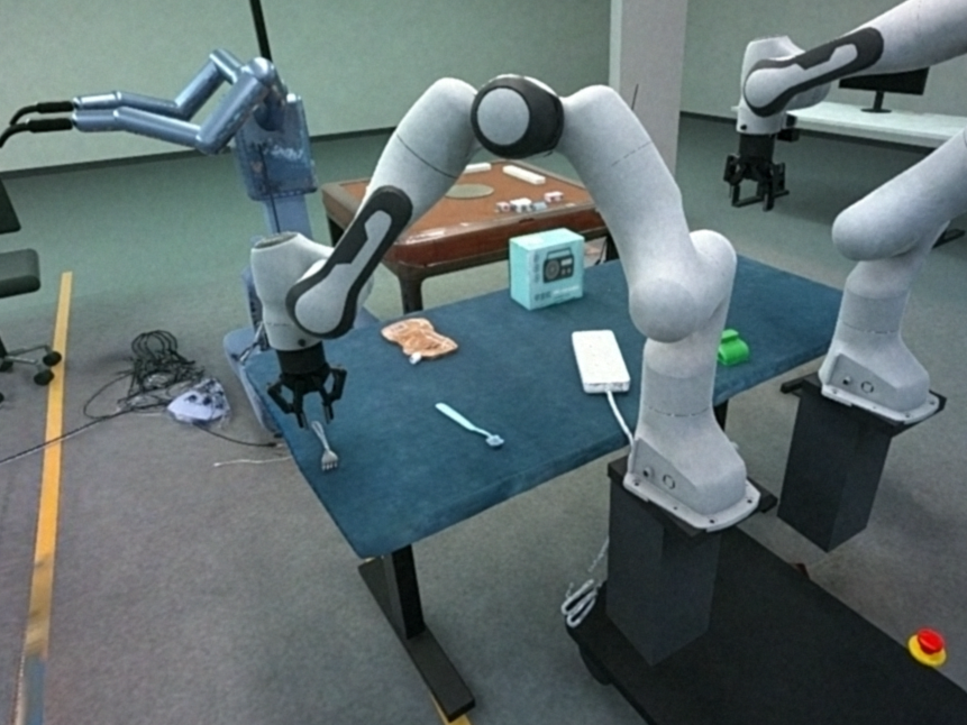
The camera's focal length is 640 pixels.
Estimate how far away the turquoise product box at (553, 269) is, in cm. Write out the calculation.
Real size ≈ 19.8 cm
Edge pixels: (510, 269), (584, 269)
Apparent size = 584 − 510 = 74 px
Distance = focal length × real size / apparent size = 640 × 19.8 / 74 = 171.2 cm
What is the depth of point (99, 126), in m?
1.757
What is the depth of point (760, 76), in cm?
115.0
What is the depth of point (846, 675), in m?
1.362
